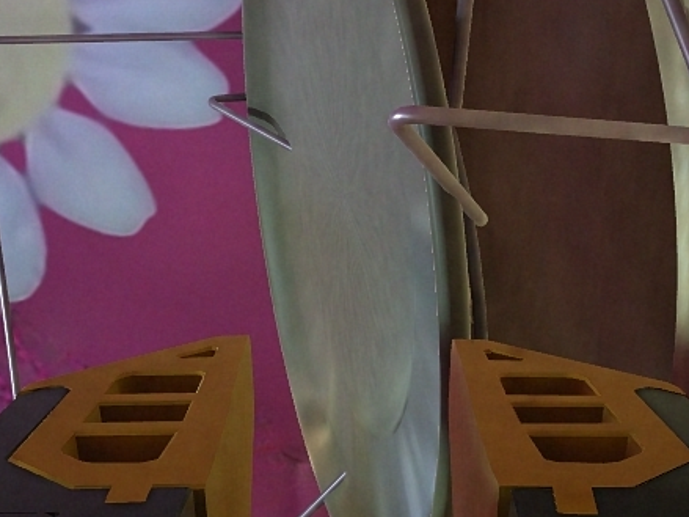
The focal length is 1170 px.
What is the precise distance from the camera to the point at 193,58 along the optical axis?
0.35m

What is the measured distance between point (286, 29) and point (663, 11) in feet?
0.44

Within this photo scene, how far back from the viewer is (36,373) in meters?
0.39

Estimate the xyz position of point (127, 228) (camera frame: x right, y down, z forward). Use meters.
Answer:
(-0.068, -0.009, 0.369)

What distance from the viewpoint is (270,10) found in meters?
0.30

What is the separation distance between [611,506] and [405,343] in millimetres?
111

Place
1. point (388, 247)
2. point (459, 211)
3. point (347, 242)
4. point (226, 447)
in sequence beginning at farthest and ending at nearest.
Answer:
point (347, 242)
point (388, 247)
point (459, 211)
point (226, 447)

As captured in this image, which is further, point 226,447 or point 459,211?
point 459,211

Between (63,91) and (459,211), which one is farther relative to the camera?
(63,91)

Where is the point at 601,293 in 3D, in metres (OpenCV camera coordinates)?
(0.055, 0.007, 0.252)

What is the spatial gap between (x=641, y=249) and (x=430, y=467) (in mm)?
63

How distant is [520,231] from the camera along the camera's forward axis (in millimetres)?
294

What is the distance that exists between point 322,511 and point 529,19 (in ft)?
0.77

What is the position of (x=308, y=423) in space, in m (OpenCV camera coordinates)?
(-0.009, 0.043, 0.304)

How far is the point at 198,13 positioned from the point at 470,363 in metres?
0.22

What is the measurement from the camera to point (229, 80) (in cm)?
35.4

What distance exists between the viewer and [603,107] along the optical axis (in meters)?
0.24

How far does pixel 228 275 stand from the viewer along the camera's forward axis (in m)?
0.39

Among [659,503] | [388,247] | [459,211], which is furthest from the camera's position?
[388,247]

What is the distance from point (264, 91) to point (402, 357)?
0.392 ft

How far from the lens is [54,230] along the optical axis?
362 millimetres

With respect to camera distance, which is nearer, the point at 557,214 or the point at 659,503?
the point at 659,503

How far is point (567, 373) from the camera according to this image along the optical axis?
0.15 meters
